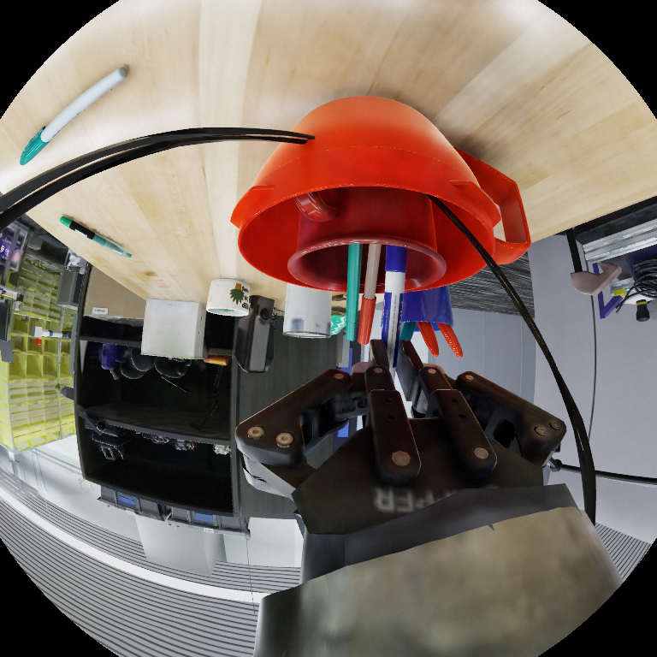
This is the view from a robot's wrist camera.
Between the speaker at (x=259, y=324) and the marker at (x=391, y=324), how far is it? 46.2 cm
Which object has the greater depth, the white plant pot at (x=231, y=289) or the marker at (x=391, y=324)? The white plant pot
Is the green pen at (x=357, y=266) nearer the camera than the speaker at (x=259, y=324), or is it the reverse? The green pen
